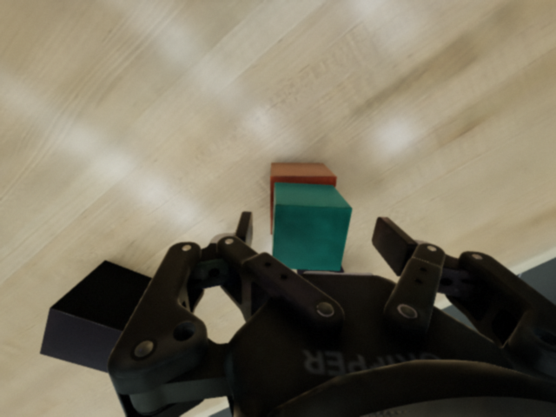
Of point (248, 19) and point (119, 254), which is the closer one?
point (248, 19)

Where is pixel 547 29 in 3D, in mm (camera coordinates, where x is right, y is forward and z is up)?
(210, 174, 139)

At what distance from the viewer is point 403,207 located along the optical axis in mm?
232

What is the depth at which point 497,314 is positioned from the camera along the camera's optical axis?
0.294 ft

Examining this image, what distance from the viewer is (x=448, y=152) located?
210 millimetres

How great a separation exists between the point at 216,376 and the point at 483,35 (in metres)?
0.278

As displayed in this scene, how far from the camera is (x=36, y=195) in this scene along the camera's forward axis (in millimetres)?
220

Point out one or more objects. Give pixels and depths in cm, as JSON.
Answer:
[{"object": "red cube", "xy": [325, 176], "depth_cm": 16.6}, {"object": "green cube", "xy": [307, 207], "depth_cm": 12.7}]

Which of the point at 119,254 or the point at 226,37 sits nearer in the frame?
the point at 226,37

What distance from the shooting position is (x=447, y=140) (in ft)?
0.675

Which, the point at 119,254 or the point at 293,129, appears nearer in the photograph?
the point at 293,129

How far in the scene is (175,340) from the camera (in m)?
0.060

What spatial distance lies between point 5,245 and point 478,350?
394 millimetres

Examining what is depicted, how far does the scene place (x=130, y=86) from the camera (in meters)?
0.184

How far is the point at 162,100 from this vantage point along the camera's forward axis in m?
0.189

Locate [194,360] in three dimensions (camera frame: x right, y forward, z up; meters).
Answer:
(-0.023, 0.061, -0.041)

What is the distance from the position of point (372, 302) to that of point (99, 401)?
1.656 feet

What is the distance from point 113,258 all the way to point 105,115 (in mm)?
152
